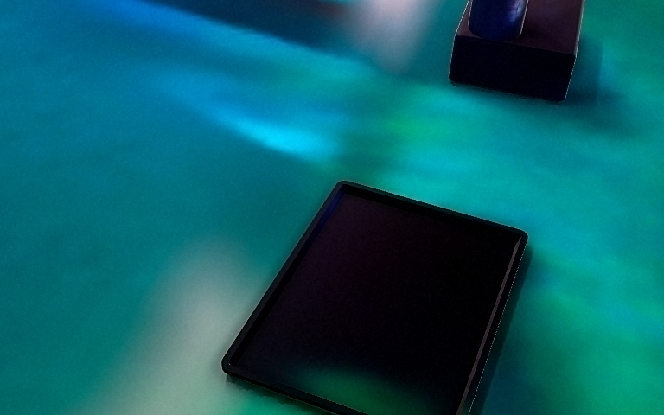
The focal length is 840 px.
The depth of the point at <501, 218> is 72.7 cm.
The camera is separated from the point at <240, 205> by 72.6 cm.
Judging by eye, the point at <220, 206> is 72.4 cm from the camera.
